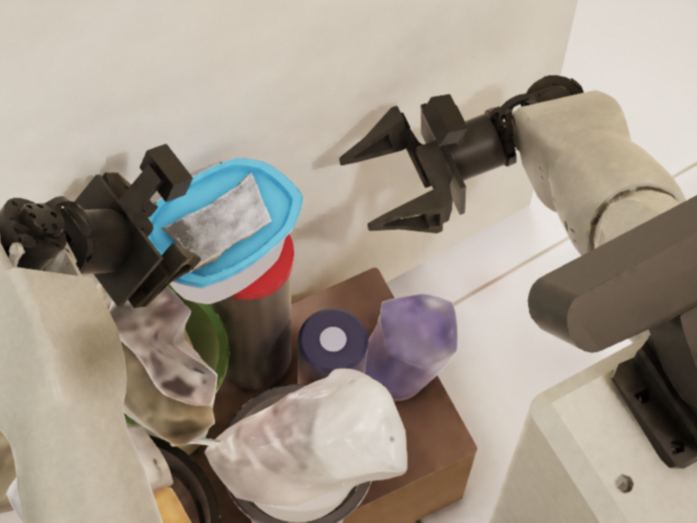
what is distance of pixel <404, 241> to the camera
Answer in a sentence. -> From where the picture was taken, pixel <404, 241> is about 2.26 meters away.
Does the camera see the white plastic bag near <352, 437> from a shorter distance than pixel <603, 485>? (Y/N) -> N
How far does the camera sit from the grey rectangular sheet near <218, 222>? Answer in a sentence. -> Looking through the camera, the grey rectangular sheet near <218, 222> is about 1.74 meters away.
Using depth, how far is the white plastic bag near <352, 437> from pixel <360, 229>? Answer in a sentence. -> Going straight from the white plastic bag near <352, 437> to pixel <360, 229> covers 0.44 meters.
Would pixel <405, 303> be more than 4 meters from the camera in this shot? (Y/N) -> N
